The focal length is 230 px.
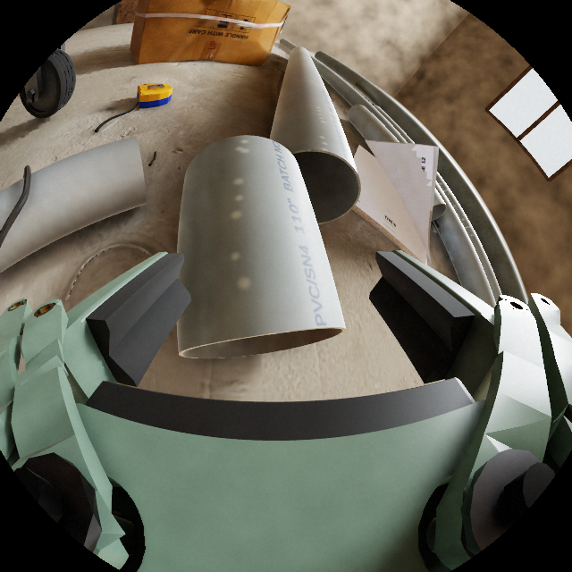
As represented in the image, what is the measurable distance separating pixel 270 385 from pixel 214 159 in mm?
196

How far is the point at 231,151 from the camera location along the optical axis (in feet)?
0.468

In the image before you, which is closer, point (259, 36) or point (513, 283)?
point (259, 36)

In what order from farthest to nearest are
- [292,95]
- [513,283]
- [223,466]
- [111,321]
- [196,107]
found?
1. [513,283]
2. [196,107]
3. [292,95]
4. [111,321]
5. [223,466]

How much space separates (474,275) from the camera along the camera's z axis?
1.310 ft

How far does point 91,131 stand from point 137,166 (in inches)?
9.70

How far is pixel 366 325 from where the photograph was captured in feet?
0.889

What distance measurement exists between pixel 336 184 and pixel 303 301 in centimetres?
24.9

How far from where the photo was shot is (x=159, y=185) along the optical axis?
9.07 inches

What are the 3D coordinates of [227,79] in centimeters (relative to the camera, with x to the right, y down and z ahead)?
(-16.6, -58.8, 44.0)

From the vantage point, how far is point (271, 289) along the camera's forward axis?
0.351ft

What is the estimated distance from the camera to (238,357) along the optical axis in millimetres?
196

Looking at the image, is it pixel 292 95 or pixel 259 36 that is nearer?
pixel 292 95

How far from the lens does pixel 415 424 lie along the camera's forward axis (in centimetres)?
1.9

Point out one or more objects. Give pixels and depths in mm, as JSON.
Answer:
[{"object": "yellow blue tape measure", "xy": [151, 99], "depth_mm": 265}, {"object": "folded white paper", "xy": [394, 168], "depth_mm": 365}]

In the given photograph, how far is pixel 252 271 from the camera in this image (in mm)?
109

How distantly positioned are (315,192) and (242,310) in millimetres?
266

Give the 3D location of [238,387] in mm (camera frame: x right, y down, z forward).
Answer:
(-42, 90, 185)
